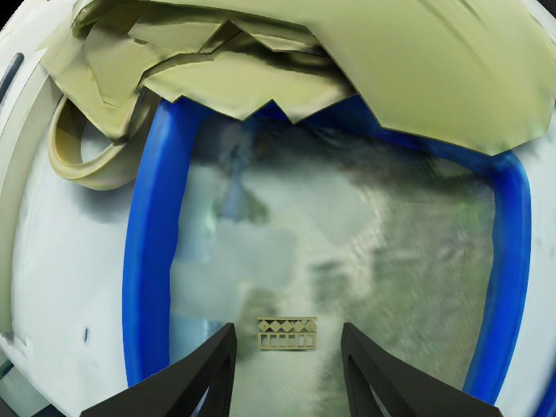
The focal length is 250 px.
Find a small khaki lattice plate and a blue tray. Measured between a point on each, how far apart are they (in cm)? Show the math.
Small khaki lattice plate: pixel (277, 325), depth: about 10.9 cm
Blue tray: pixel (162, 192), depth: about 9.9 cm
Offset in the image plane: about 8.0 cm
Depth offset = 10.9 - 9.9 = 1.0 cm
Straight-line distance = sqrt(offset in the image plane^2 + depth offset^2) = sqrt(8.0^2 + 1.0^2) = 8.1 cm
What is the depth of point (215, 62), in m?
0.09
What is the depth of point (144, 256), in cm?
9.1
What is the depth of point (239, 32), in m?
0.09
